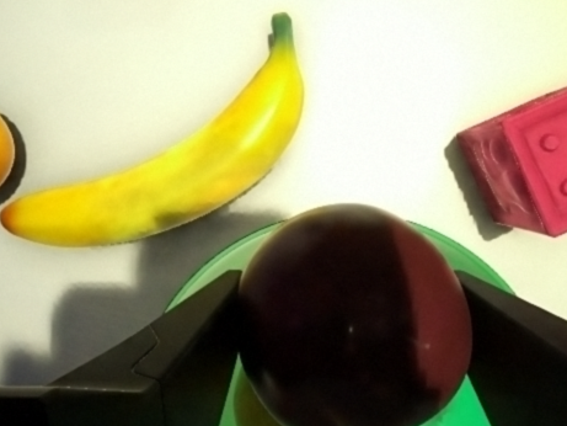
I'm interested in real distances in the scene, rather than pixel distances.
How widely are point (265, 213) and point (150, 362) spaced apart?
0.166 metres

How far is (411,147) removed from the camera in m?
0.224

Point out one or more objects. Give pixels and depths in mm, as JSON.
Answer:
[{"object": "round dark red toy", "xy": [316, 317], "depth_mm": 77}, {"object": "pink cube", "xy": [565, 187], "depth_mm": 171}, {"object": "yellow banana", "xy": [199, 180], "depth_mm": 195}]

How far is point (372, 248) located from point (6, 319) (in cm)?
24.1

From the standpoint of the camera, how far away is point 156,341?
0.073 meters

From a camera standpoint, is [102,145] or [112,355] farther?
[102,145]

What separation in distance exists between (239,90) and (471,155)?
129mm

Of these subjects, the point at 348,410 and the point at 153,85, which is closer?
the point at 348,410

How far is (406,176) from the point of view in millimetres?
225

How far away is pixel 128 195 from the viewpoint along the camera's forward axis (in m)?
0.200

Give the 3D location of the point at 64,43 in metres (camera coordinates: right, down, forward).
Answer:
(-0.122, -0.094, 0.229)

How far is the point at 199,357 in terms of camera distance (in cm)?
7.8

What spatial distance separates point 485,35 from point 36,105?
9.84 inches

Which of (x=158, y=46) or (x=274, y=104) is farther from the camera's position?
(x=158, y=46)

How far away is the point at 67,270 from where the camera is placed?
9.43 inches

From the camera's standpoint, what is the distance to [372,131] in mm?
224

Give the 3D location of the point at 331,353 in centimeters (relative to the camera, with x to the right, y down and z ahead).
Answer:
(0.8, 2.4, 7.5)

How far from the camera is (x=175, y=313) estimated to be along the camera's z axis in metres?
0.084
